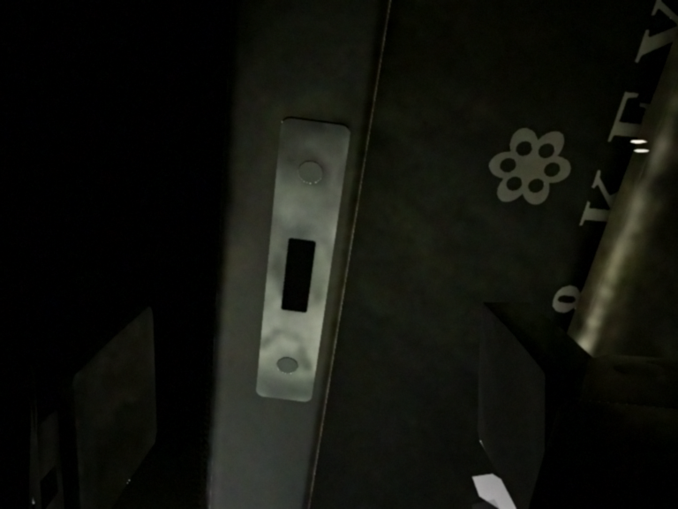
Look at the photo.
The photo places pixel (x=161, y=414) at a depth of 0.238 meters.
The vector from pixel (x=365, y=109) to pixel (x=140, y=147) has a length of 0.081 meters.
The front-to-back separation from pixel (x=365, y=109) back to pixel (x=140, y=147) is 0.064 meters.
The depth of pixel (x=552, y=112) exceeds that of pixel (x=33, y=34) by 0.025 meters.
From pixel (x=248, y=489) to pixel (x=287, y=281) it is 0.054 meters.
